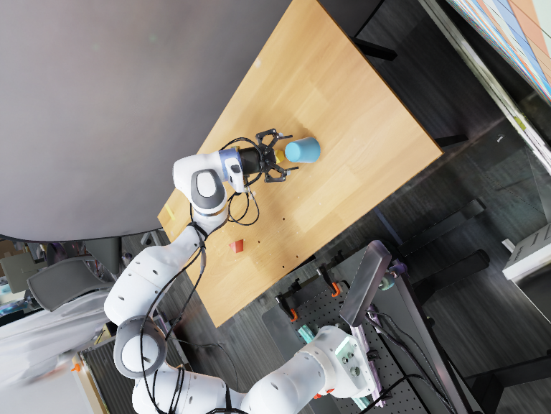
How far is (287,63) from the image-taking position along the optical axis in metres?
1.08

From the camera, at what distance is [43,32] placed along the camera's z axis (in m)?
0.94

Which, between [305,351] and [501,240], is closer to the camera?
[305,351]

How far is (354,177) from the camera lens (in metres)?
1.00

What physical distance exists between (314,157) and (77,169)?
3.327 feet

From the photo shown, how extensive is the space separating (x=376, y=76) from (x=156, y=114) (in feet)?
2.95

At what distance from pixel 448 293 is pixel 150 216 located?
5.484ft

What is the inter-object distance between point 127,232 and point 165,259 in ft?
4.99

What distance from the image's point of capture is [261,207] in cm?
126.8

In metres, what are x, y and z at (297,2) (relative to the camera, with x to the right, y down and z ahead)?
(0.062, -0.576, 1.018)

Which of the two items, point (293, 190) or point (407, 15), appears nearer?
point (293, 190)

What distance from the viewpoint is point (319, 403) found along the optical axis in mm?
1270

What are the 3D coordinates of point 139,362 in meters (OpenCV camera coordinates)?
(-0.270, 0.308, 0.715)

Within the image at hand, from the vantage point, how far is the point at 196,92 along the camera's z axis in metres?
1.44

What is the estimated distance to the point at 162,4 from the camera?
3.424ft

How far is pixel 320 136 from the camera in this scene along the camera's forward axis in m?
1.05

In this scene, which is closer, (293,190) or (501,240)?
(293,190)

